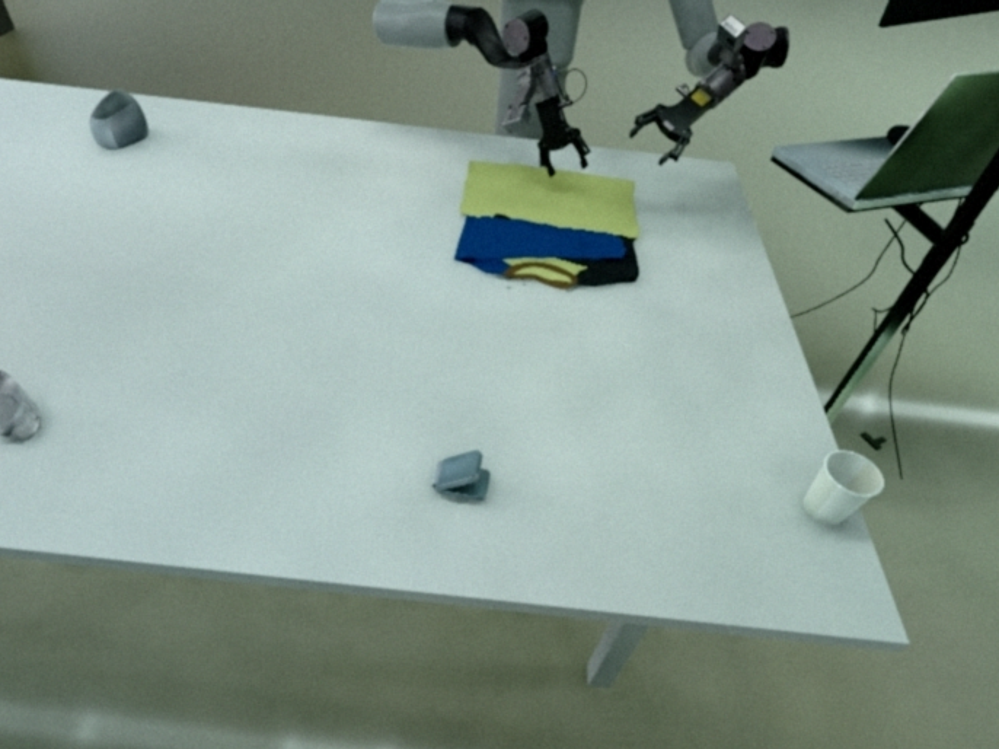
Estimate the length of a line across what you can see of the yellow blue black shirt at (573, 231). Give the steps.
Real size ≈ 34.0 cm
Endpoints: (466, 216), (636, 240)
Size in pixels = sqrt((636 - 466)^2 + (240 - 216)^2) = 172 px
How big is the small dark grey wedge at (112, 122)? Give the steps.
Real size ≈ 11.3 cm
Endpoints: (91, 133), (140, 108)
Size in pixels = sqrt((140 - 91)^2 + (133 - 108)^2) = 55 px
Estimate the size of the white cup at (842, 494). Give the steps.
Real size ≈ 9.9 cm
Endpoints: (827, 524), (862, 456)
Size in pixels = sqrt((862 - 827)^2 + (524 - 456)^2) = 76 px
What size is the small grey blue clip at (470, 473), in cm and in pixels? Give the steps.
Real size ≈ 7.3 cm
Endpoints: (435, 468), (490, 477)
Size in pixels = sqrt((490 - 435)^2 + (477 - 468)^2) = 56 px
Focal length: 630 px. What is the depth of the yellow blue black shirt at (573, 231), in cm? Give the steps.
Distance = focal length * real size / size in pixels = 630 * 34.0 / 172 = 124.5 cm
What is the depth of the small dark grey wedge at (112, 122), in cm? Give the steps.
Distance = focal length * real size / size in pixels = 630 * 11.3 / 55 = 129.4 cm
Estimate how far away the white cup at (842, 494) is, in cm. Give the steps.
Distance = focal length * real size / size in pixels = 630 * 9.9 / 76 = 82.1 cm
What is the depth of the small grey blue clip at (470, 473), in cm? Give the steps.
Distance = focal length * real size / size in pixels = 630 * 7.3 / 56 = 82.1 cm
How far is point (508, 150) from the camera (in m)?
1.467
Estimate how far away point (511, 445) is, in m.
0.875
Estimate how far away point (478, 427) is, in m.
0.892
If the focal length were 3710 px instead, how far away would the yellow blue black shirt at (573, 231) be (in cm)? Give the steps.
Distance = focal length * real size / size in pixels = 3710 * 34.0 / 172 = 733.4 cm
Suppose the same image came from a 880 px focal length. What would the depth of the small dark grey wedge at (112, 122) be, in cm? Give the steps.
Distance = focal length * real size / size in pixels = 880 * 11.3 / 55 = 180.8 cm
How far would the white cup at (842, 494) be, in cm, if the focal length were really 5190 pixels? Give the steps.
Distance = focal length * real size / size in pixels = 5190 * 9.9 / 76 = 676.1 cm
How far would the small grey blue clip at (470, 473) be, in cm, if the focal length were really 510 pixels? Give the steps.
Distance = focal length * real size / size in pixels = 510 * 7.3 / 56 = 66.5 cm
